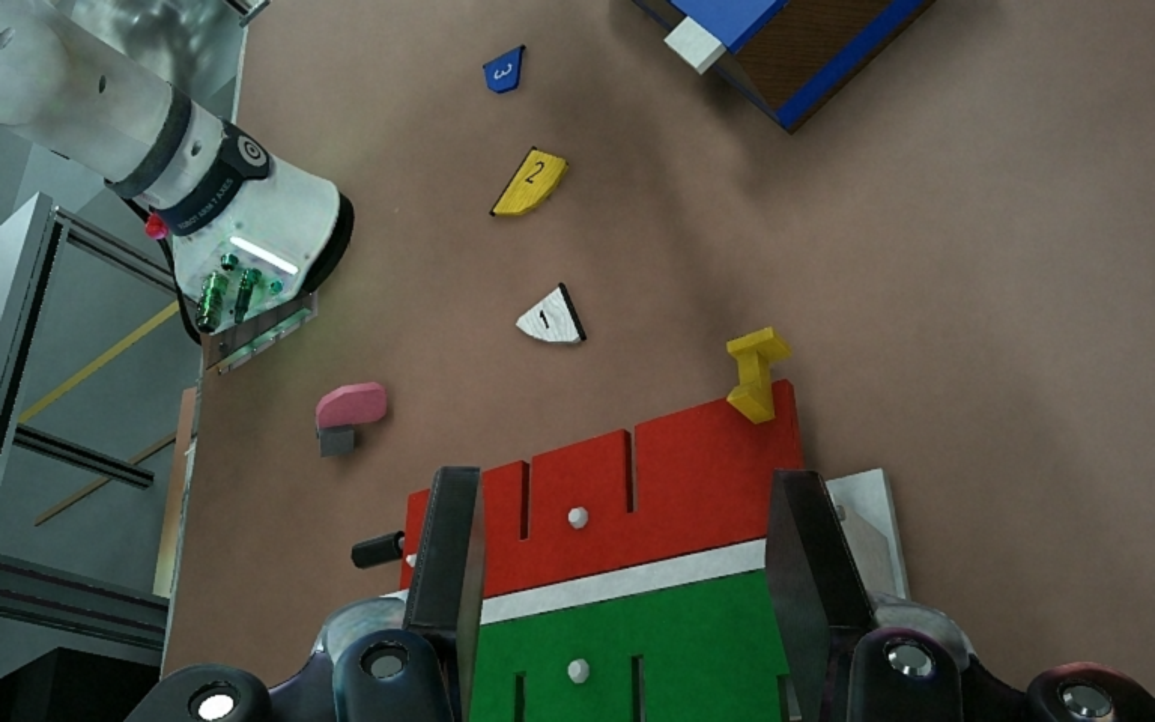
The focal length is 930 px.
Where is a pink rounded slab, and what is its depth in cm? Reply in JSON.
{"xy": [367, 403], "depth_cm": 83.6}
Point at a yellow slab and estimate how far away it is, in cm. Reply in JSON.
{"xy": [536, 173], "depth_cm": 86.5}
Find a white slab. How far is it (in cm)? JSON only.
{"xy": [557, 315], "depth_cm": 76.7}
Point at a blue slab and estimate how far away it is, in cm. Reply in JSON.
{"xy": [500, 75], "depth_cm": 97.3}
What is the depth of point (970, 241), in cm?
58.1
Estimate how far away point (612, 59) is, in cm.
87.9
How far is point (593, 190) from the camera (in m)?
0.815
